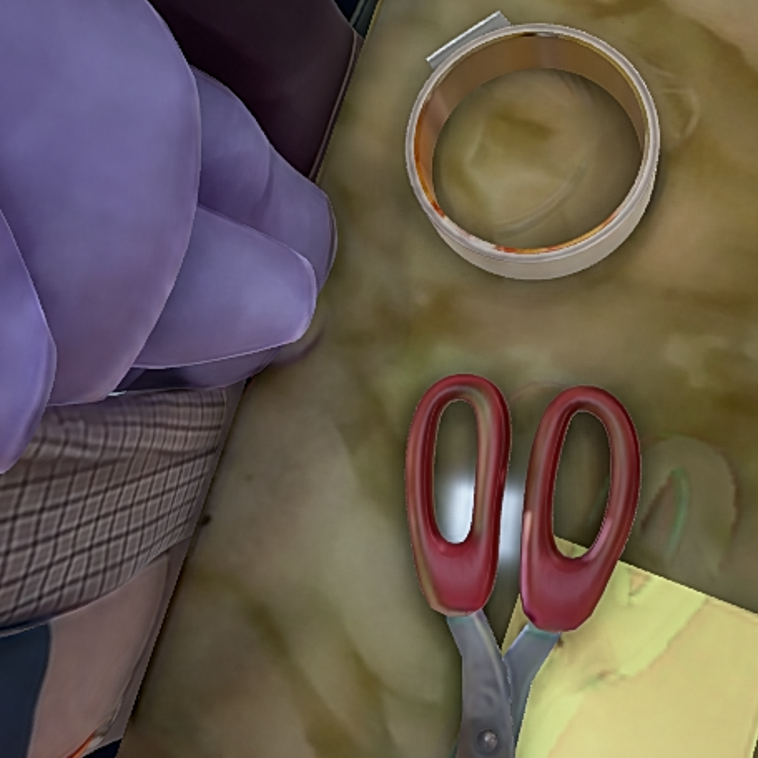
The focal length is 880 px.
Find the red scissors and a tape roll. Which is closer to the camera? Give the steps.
Red scissors: pixel (471, 574), depth ≈ 28.3 cm
Tape roll: pixel (444, 92), depth ≈ 31.3 cm
Depths: 28.3 < 31.3
Closer to the camera: red scissors
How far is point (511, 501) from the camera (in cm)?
29.6
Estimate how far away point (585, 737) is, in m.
0.276
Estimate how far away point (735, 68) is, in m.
0.319
